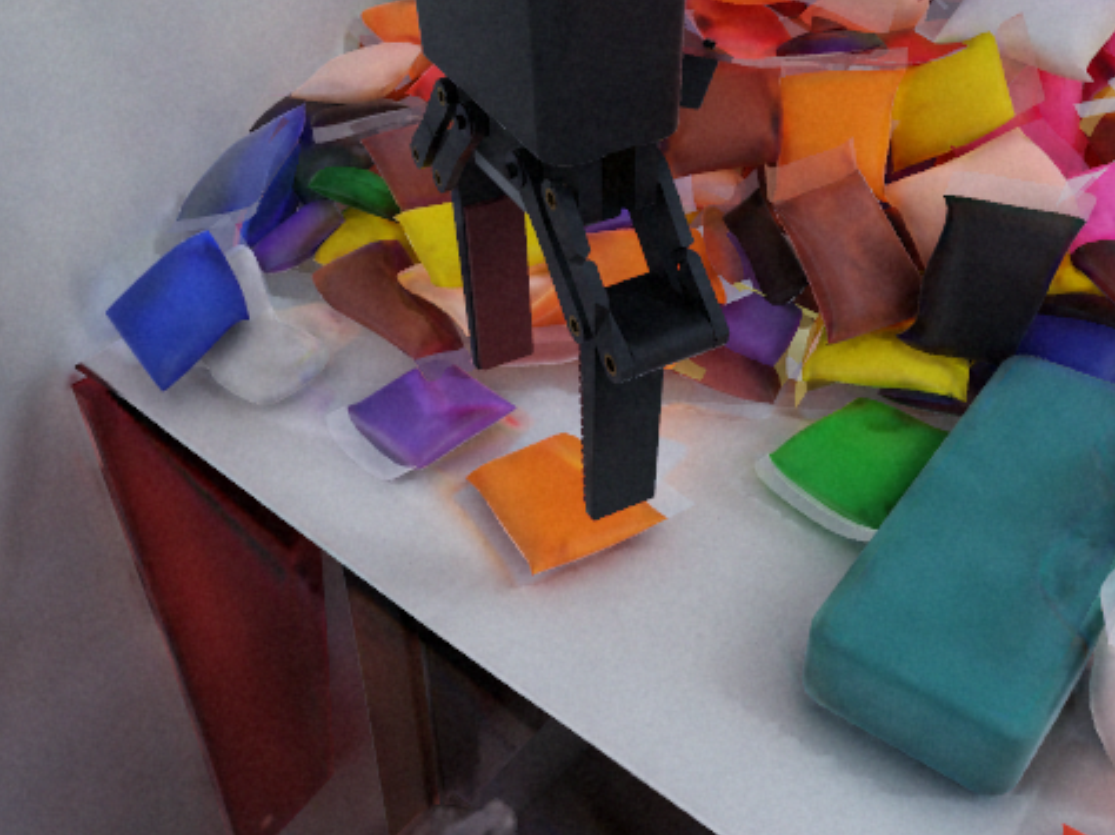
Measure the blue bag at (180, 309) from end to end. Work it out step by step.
True span ~ 6.7 cm
Edge pixels: (130, 350), (251, 253)
Span in the image = sqrt((251 - 130)**2 + (350 - 253)**2) = 155 px
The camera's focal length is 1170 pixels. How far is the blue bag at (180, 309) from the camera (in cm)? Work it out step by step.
Depth = focal length * true span / span in the image = 1170 * 6.7 / 155 = 50.6 cm
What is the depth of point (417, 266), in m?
0.499
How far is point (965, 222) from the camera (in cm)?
42.2
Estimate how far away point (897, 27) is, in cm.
51.4
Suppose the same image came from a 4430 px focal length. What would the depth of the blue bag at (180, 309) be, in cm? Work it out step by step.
Depth = focal length * true span / span in the image = 4430 * 6.7 / 155 = 191.5 cm
